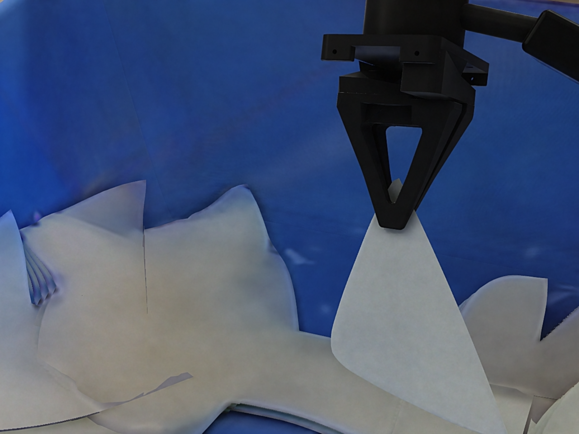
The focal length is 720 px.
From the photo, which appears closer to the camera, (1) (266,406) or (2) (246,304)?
(1) (266,406)

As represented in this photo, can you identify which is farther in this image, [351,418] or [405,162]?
[405,162]

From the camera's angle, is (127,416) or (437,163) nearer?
(437,163)

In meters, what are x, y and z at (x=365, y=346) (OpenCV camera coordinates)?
(0.045, 0.077, 0.430)

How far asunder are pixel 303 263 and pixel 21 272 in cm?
21.2

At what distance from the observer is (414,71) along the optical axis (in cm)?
35.9

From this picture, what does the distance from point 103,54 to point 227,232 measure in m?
0.179

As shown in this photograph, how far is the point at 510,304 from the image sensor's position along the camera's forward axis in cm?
51.4

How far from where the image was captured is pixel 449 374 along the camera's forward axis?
405 mm

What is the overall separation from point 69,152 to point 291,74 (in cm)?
18.9

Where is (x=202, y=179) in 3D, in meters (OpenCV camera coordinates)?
(-0.077, -0.033, 0.637)

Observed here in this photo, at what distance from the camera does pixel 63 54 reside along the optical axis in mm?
573

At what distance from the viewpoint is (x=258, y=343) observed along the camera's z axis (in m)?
0.503

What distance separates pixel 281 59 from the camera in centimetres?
59.0

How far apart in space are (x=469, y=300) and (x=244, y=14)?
0.939ft

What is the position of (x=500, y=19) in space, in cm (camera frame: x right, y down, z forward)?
(11.0, -10.3, 37.8)

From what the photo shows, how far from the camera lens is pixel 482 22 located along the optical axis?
382 mm

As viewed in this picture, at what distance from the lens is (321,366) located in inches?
19.30

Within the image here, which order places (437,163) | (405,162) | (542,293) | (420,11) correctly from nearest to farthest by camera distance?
(420,11) < (437,163) < (542,293) < (405,162)

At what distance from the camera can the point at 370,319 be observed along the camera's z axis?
1.403ft

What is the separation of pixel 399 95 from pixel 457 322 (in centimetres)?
12.9

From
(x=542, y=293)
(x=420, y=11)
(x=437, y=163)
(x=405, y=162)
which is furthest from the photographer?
(x=405, y=162)

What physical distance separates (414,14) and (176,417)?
0.281 m
